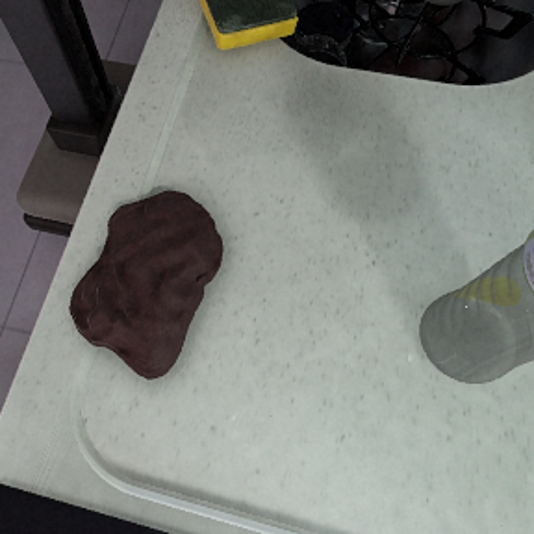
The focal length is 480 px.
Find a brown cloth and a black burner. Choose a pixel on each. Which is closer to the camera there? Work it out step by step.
Brown cloth: pixel (117, 312), depth: about 34.3 cm
Black burner: pixel (327, 43), depth: about 57.8 cm
Depths: 34.3 < 57.8
Closer: brown cloth
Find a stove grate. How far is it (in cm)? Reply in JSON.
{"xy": [512, 28], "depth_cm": 53.3}
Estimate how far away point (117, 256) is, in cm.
35.7
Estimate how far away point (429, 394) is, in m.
0.33
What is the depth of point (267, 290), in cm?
36.6
